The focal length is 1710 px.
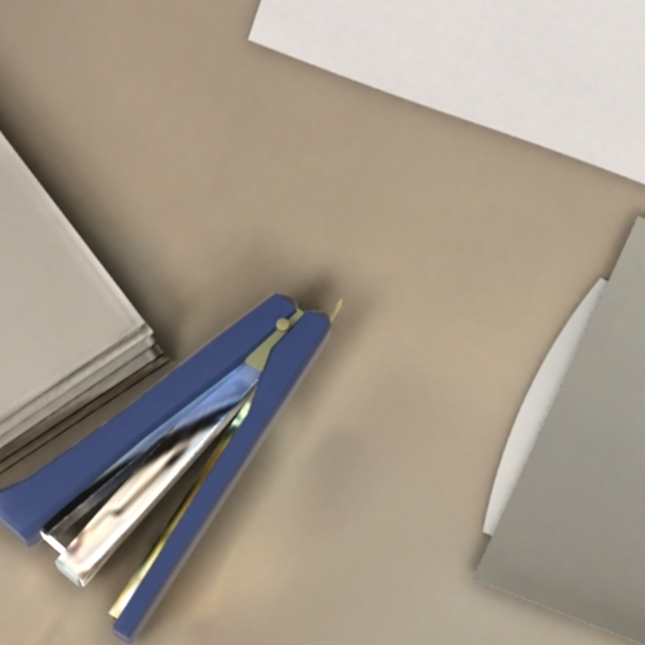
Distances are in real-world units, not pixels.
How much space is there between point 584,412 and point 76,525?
0.166m

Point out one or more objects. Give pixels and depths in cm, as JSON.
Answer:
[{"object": "thin white sheet", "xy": [546, 383], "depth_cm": 55.5}, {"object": "blue stapler", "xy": [155, 444], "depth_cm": 53.8}]

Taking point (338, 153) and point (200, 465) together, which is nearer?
point (200, 465)

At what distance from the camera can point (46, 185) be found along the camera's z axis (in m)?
0.569

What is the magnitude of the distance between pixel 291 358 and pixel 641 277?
0.123 meters

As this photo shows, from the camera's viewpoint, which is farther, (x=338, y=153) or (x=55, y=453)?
(x=338, y=153)

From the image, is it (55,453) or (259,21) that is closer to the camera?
(55,453)

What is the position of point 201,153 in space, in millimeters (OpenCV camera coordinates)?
(-41, -57, 576)

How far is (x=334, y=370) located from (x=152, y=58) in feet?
0.417

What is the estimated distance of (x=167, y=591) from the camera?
528 mm

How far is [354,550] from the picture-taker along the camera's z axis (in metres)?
0.535

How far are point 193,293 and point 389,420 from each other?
0.076 metres

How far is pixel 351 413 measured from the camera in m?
0.550

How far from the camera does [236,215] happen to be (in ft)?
1.867

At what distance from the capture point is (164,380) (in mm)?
527

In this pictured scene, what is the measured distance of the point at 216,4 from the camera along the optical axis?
0.594 meters

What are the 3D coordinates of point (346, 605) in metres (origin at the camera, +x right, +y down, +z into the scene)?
(0.007, 0.088, 0.530)

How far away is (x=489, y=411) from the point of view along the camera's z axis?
55.3 cm
